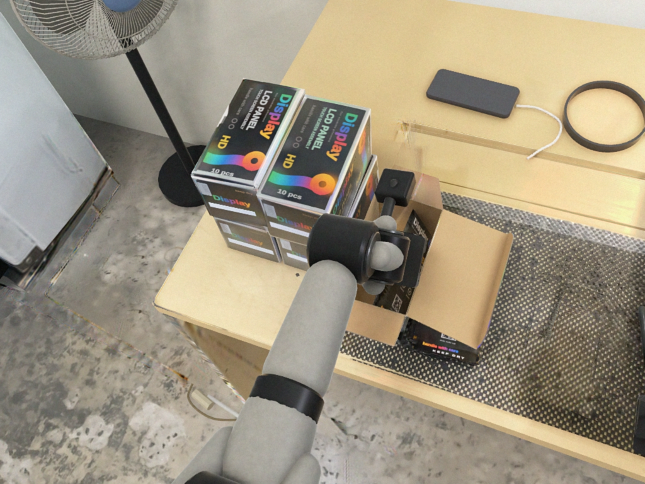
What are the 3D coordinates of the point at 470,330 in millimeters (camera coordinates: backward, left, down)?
(-729, -193, 115)

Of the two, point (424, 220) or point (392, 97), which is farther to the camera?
point (392, 97)

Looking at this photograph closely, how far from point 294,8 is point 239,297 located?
2.736 ft

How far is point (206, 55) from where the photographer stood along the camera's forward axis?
1.66m

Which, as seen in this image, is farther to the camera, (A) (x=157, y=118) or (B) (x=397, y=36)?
(A) (x=157, y=118)

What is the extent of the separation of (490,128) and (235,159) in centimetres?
48.6

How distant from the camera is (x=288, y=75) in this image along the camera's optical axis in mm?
1118

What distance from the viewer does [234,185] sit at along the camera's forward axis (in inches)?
29.03

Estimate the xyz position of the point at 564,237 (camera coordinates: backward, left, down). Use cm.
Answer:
(-86.1, -37.3, -0.6)

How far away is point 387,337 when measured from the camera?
0.69 metres

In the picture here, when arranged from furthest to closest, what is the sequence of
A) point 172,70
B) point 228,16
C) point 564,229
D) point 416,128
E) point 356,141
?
point 172,70 → point 228,16 → point 416,128 → point 564,229 → point 356,141

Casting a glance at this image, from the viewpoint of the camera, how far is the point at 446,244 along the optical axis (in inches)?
30.34

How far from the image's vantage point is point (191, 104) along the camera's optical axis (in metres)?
1.90

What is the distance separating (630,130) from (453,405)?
1.886ft

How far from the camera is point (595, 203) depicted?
0.89 metres

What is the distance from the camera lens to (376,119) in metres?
1.03

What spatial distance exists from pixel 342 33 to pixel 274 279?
57.9cm
